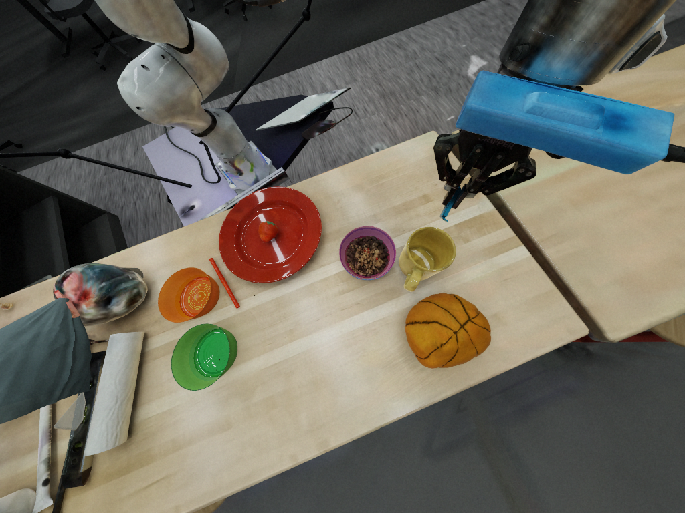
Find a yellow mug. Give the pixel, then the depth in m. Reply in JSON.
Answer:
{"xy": [421, 250], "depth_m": 0.464}

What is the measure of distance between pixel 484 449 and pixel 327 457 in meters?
0.868

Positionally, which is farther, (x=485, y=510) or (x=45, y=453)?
(x=485, y=510)

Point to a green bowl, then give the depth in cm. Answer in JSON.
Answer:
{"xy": [193, 357], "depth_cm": 43.4}

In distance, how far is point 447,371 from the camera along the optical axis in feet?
1.290

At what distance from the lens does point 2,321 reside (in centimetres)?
50.7

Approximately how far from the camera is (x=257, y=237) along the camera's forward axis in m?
0.514

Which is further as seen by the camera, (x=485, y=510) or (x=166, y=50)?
(x=485, y=510)

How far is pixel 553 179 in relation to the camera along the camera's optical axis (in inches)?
19.68

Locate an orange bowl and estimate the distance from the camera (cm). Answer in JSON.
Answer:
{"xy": [190, 298], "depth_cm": 48.1}

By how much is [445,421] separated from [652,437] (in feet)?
3.369

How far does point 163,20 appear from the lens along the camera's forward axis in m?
0.341

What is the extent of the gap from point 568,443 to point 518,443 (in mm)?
251

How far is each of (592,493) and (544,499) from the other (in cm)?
23.5

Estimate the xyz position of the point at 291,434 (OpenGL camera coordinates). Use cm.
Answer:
(-9.8, -34.0, -38.2)

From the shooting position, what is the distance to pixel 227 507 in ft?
3.692

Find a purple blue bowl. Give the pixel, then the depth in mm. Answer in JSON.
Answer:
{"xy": [386, 238], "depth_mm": 442}

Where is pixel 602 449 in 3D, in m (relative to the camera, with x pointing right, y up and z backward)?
(1.357, -1.011, -1.046)

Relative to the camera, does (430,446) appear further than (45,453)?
Yes

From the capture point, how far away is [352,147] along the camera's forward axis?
1.785 m

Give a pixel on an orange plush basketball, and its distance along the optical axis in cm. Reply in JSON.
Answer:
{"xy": [461, 336], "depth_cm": 31.0}

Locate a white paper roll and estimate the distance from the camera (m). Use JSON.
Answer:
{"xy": [120, 397], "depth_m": 0.392}

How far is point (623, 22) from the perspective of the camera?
5.34 inches
